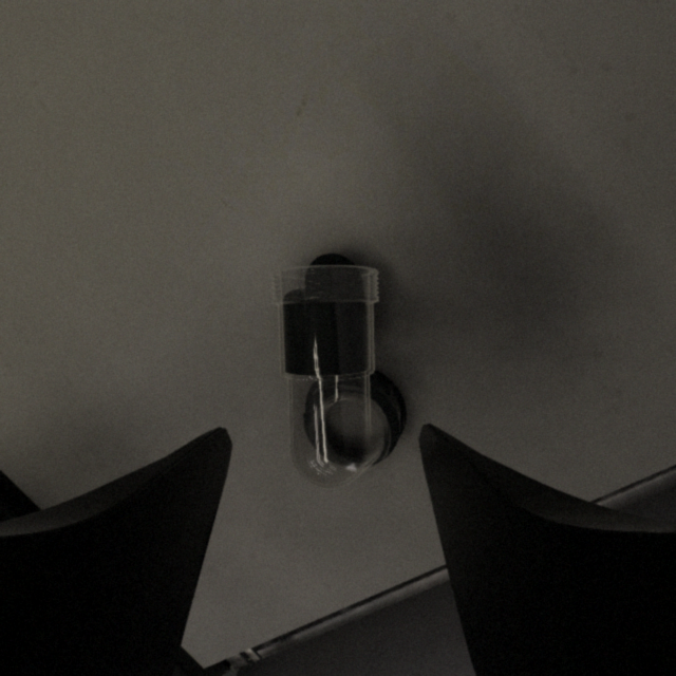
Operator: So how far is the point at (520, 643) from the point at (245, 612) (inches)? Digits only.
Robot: 13.3
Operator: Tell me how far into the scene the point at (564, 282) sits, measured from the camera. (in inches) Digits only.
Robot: 7.7
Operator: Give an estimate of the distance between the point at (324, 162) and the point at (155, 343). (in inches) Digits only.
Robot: 6.8
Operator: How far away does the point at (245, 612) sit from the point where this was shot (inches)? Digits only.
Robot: 12.8
